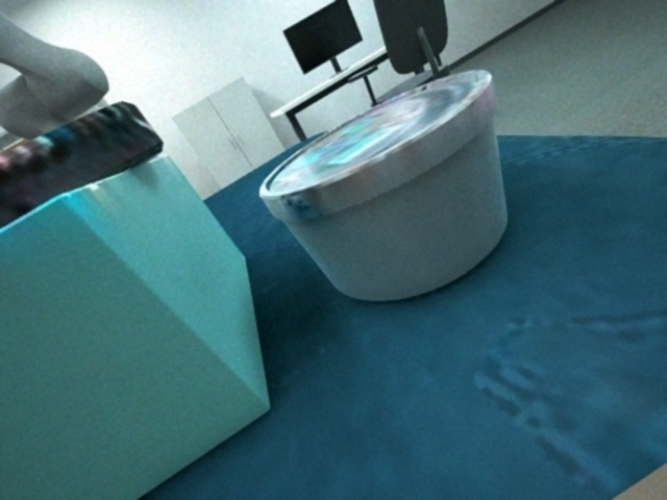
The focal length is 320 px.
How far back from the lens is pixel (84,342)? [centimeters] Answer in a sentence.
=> Relative to the camera, pixel (84,342) sits at a depth of 9.4cm.
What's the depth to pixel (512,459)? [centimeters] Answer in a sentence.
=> The distance from the camera to pixel (512,459) comes out to 7.6cm.
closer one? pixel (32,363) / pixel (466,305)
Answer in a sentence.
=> Depth-wise, of pixel (32,363) and pixel (466,305), the nearer is pixel (32,363).
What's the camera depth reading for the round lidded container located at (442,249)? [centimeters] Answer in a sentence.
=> Measured from the camera, the round lidded container located at (442,249) is 12.0cm away.
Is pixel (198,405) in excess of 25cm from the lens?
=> Nope
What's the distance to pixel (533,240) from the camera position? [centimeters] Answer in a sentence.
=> Pixel (533,240) is at a depth of 13.0cm.
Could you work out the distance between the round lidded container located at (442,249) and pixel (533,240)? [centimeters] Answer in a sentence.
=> The segment joining the round lidded container located at (442,249) and pixel (533,240) has a length of 4.1cm.
